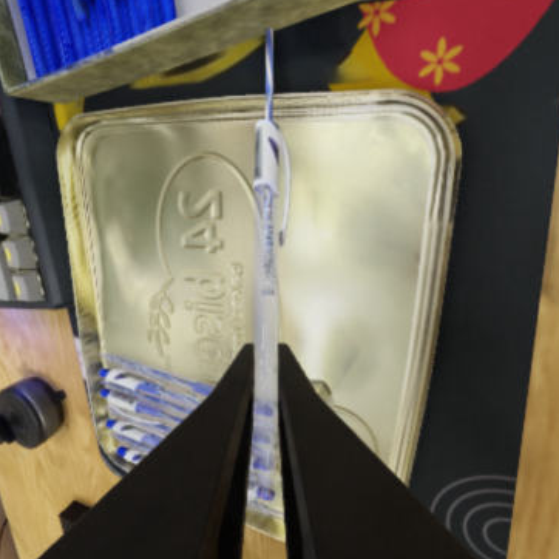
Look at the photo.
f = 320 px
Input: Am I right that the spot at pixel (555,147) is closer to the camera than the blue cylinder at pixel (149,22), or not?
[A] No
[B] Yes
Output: [B]
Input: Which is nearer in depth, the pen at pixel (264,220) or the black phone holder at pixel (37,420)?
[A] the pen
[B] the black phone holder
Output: [A]
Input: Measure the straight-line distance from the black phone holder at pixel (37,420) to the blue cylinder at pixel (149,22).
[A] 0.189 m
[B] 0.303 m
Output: [B]
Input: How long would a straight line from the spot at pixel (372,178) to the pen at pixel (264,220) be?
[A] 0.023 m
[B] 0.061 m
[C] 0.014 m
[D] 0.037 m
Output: [B]
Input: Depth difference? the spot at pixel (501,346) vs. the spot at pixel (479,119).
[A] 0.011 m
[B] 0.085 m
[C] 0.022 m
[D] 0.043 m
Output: [C]
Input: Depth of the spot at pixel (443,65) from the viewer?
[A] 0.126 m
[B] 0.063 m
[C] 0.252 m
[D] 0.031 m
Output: [A]
